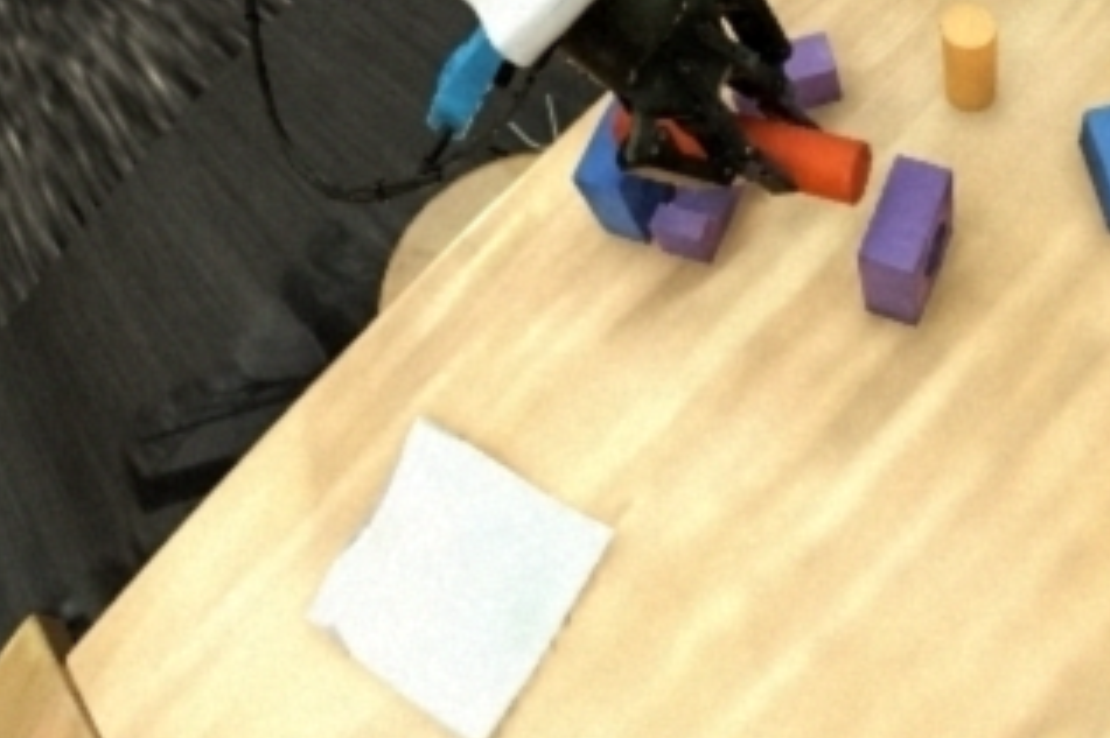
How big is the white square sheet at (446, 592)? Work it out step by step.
Actual size ≈ 16.8 cm
Edge pixels: (391, 685), (516, 476)
Size in pixels = √((516 - 391)² + (685 - 476)²) = 244 px
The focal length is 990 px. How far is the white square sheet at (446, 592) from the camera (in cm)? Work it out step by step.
Distance = focal length × actual size / size in pixels = 990 × 16.8 / 244 = 68.2 cm
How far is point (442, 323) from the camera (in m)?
0.733
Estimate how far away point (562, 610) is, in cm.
62.3
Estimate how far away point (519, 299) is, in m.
0.717
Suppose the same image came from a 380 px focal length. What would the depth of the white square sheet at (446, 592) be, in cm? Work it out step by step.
Distance = focal length × actual size / size in pixels = 380 × 16.8 / 244 = 26.2 cm
